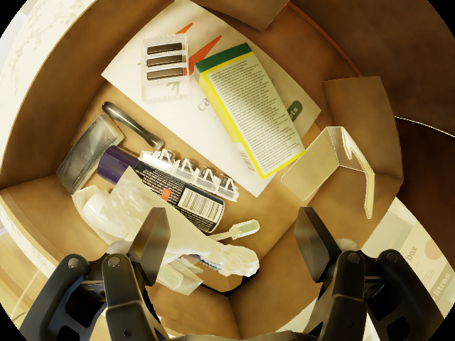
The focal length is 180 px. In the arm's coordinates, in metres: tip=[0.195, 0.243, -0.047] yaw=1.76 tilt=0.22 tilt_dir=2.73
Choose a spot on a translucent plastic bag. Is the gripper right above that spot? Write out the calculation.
Translucent plastic bag: pixel (135, 208)
Where the gripper would land: (224, 189)
Offset right in the picture ≈ -0.065 m
Offset up in the picture ≈ -0.003 m
Picture right, in the arm's axes = (cos(yaw), sin(yaw)) = (cos(1.76), sin(1.76)) = (-0.188, 0.982)
Picture up, in the arm's axes = (-sin(yaw), cos(yaw)) = (-0.982, -0.188)
Move = offset right · picture right + offset up · picture up = -0.065 · (-0.188, 0.982) + (-0.003) · (-0.982, -0.188) = (0.015, -0.063) m
Goal = tip + move = (0.195, 0.243) + (0.015, -0.063) = (0.210, 0.180) m
Length of the move = √(0.015² + (-0.063)²) = 0.065 m
Lined up (within 0.02 m)? 0.065 ≥ 0.02, so no
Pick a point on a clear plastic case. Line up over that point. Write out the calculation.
Clear plastic case: pixel (165, 51)
Where the gripper would land: (224, 189)
Offset right in the picture ≈ -0.049 m
Offset up in the picture ≈ 0.117 m
Picture right, in the arm's axes = (cos(yaw), sin(yaw)) = (cos(1.76), sin(1.76)) = (-0.188, 0.982)
Picture up, in the arm's axes = (-sin(yaw), cos(yaw)) = (-0.982, -0.188)
Move = offset right · picture right + offset up · picture up = -0.049 · (-0.188, 0.982) + 0.117 · (-0.982, -0.188) = (-0.106, -0.070) m
Goal = tip + move = (0.195, 0.243) + (-0.106, -0.070) = (0.089, 0.173) m
Length of the move = √((-0.106)² + (-0.070)²) = 0.127 m
Lined up to begin with (within 0.02 m)? 0.127 ≥ 0.02, so no
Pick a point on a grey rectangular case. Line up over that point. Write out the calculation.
Grey rectangular case: pixel (97, 145)
Where the gripper would land: (224, 189)
Offset right in the picture ≈ -0.121 m
Offset up in the picture ≈ 0.040 m
Picture right, in the arm's axes = (cos(yaw), sin(yaw)) = (cos(1.76), sin(1.76)) = (-0.188, 0.982)
Picture up, in the arm's axes = (-sin(yaw), cos(yaw)) = (-0.982, -0.188)
Move = offset right · picture right + offset up · picture up = -0.121 · (-0.188, 0.982) + 0.040 · (-0.982, -0.188) = (-0.017, -0.126) m
Goal = tip + move = (0.195, 0.243) + (-0.017, -0.126) = (0.178, 0.117) m
Length of the move = √((-0.017)² + (-0.126)²) = 0.127 m
Lined up to begin with (within 0.02 m)? 0.127 ≥ 0.02, so no
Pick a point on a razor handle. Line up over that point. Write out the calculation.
Razor handle: pixel (112, 112)
Where the gripper would land: (224, 189)
Offset right in the picture ≈ -0.106 m
Offset up in the picture ≈ 0.070 m
Picture right, in the arm's axes = (cos(yaw), sin(yaw)) = (cos(1.76), sin(1.76)) = (-0.188, 0.982)
Picture up, in the arm's axes = (-sin(yaw), cos(yaw)) = (-0.982, -0.188)
Move = offset right · picture right + offset up · picture up = -0.106 · (-0.188, 0.982) + 0.070 · (-0.982, -0.188) = (-0.049, -0.117) m
Goal = tip + move = (0.195, 0.243) + (-0.049, -0.117) = (0.146, 0.126) m
Length of the move = √((-0.049)² + (-0.117)²) = 0.127 m
Lined up to begin with (within 0.02 m)? 0.127 ≥ 0.02, so no
